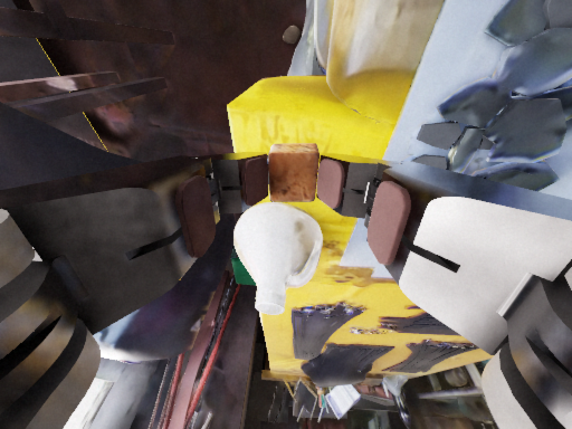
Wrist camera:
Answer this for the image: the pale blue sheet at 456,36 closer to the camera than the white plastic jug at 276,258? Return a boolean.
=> true
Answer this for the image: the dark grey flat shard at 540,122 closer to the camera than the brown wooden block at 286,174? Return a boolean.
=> false
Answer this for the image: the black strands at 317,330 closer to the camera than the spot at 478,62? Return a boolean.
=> false
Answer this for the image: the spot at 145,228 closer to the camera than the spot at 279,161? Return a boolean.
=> true
